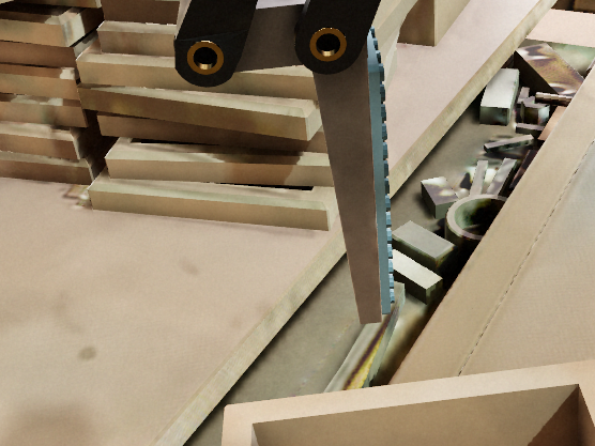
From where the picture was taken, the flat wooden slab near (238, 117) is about 16.7 inches away.
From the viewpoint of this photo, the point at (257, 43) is 5.9 inches away.
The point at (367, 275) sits 7.2 inches from the camera.
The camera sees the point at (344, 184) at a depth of 6.7 inches.
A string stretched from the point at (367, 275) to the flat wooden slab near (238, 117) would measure 10.0 inches.
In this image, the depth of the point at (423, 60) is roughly 22.6 inches.
